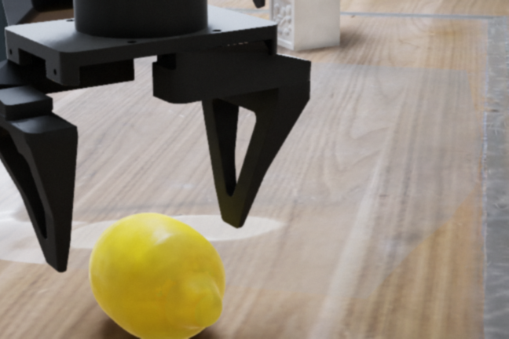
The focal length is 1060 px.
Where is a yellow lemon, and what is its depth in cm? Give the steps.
Position in the image: (144, 271)
Edge pixels: (88, 275), (225, 275)
Size in the image = 225 - 88 = 137 px
Real size ~ 6.4 cm
Depth = focal length * real size / size in the image = 1060 * 6.4 / 137 = 49.5 cm
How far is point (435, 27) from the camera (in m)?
1.149
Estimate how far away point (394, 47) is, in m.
1.061
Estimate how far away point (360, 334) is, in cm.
49.6
